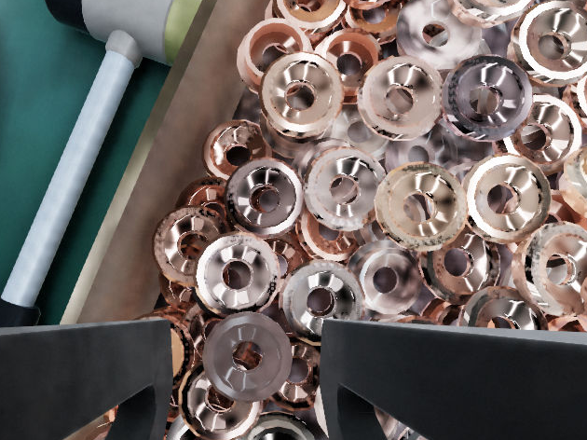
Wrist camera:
Query: I'm trying to aim at the spot at (x=187, y=115) — tell me the sideways and up/down shift.
Result: left 1.5 cm, up 4.8 cm
Query: Checking alignment with the metallic eyelet at pixel (x=420, y=175): does the arm go left or right?
Result: right
Query: Give the lateral move that would center the gripper on the small round fitting at pixel (x=266, y=333).
Result: right 0.5 cm
Query: What's the planar correction from the current tool axis to the hammer at pixel (x=77, y=0)?
Result: left 6.1 cm, up 9.3 cm
Query: Q: fingertip offset to the spot at (x=263, y=23) in gripper frame?
Result: right 0.4 cm, up 7.1 cm, forward 4.5 cm
Query: You're trying to reach the spot at (x=134, y=166). Move left or right?
Result: left
